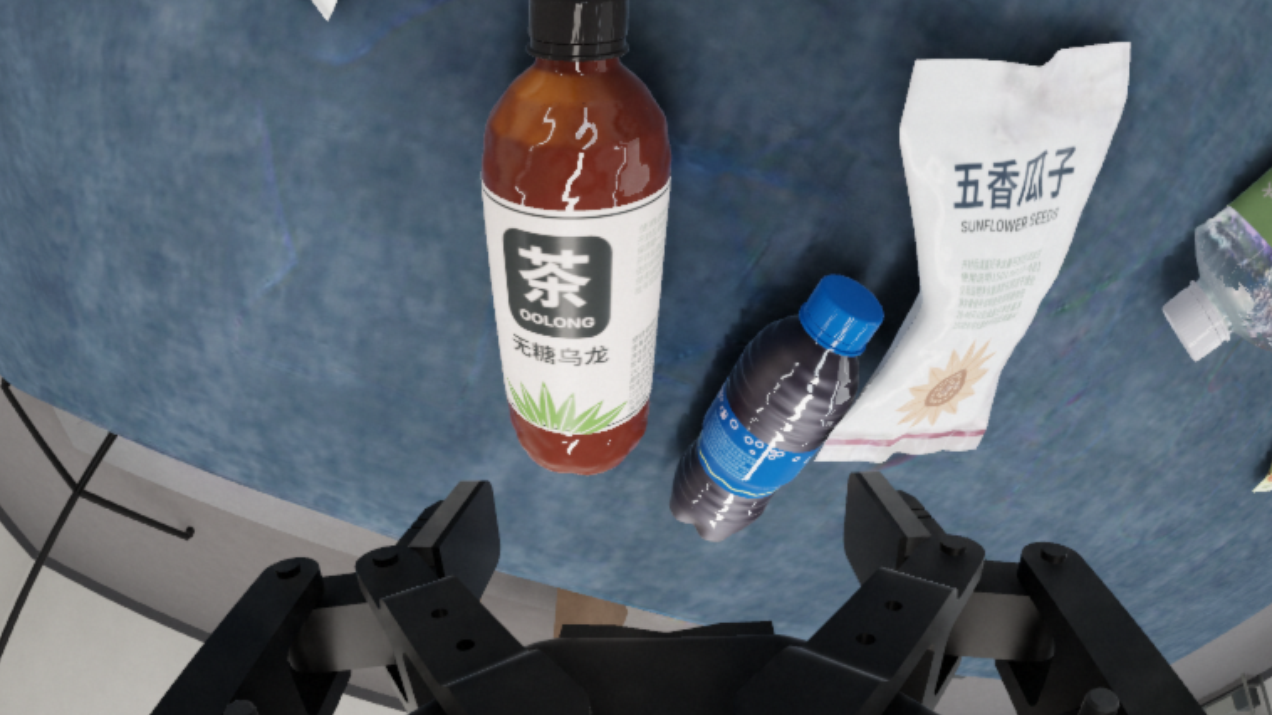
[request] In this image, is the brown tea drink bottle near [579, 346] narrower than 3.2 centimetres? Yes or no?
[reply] no
